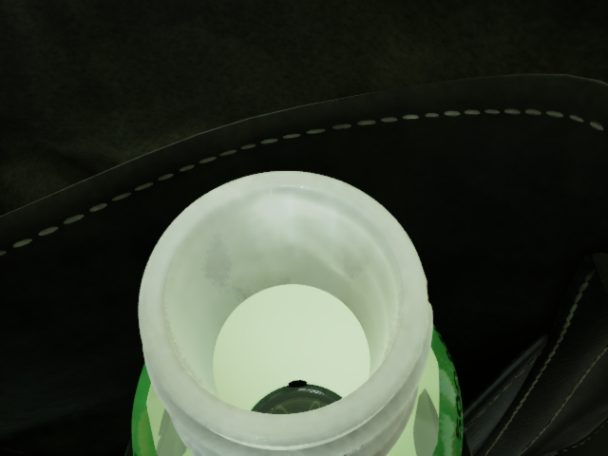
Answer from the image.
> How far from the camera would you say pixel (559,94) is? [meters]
About 0.116 meters from the camera.
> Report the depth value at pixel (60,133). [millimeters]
Around 268 millimeters.
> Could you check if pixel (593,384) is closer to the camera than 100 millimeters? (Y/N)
N
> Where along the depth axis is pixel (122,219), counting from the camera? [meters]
About 0.114 meters.
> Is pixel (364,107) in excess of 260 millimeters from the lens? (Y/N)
N
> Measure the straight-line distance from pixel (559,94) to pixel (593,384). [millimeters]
About 185 millimeters apart.
